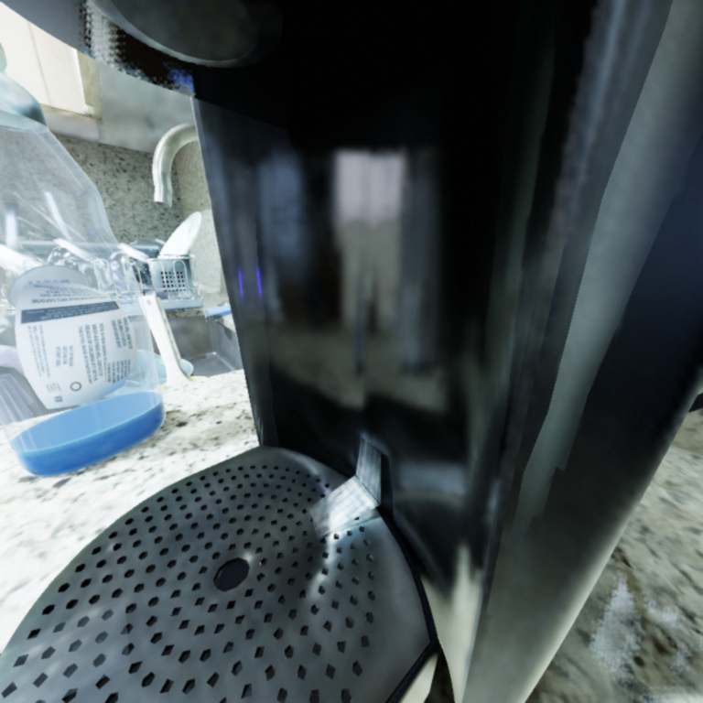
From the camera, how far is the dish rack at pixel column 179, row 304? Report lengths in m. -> 0.734 m
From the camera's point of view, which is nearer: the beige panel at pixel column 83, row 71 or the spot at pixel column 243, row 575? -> the spot at pixel column 243, row 575
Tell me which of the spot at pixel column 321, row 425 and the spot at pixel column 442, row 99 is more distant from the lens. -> the spot at pixel column 321, row 425
